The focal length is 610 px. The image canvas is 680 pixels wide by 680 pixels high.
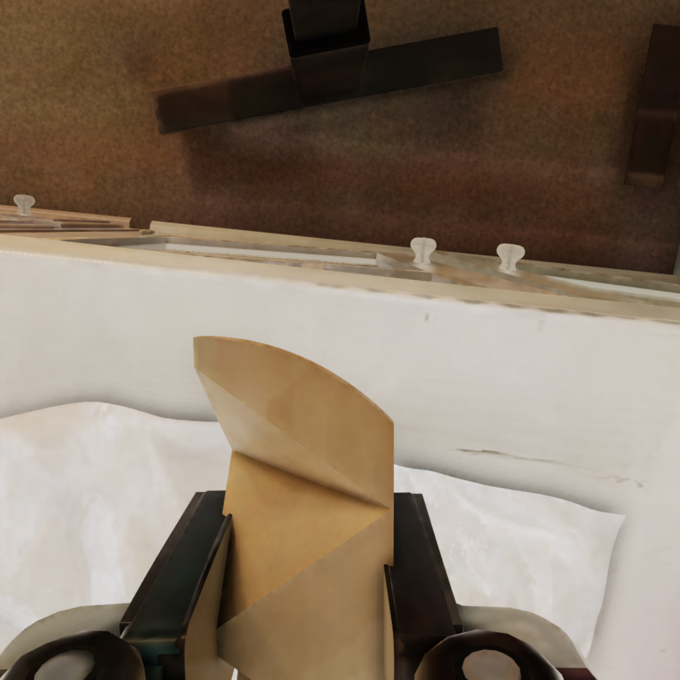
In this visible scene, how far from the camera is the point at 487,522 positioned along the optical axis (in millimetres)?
184

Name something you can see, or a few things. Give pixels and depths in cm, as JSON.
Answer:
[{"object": "light tan notched block", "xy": [300, 493], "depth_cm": 7.9}]

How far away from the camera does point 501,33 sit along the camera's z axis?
1170 mm

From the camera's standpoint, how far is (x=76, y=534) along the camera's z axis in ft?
0.582

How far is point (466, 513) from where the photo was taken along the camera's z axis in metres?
0.184

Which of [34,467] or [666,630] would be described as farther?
[666,630]

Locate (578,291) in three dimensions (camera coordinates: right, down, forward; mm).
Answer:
(190, -39, 487)

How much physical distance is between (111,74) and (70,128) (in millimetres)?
133

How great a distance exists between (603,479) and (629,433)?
0.66 inches

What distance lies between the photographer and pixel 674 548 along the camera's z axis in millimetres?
197

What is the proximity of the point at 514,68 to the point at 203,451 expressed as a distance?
120.9 cm

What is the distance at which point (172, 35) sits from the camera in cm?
116.3

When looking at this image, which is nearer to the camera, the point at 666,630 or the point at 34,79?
the point at 666,630

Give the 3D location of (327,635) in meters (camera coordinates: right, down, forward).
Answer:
(-0.001, 0.035, 0.072)

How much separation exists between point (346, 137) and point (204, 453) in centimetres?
111.2

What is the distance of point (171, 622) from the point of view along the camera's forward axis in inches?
2.37

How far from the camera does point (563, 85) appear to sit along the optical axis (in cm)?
119.0

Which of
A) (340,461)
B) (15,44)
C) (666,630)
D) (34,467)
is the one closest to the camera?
(340,461)
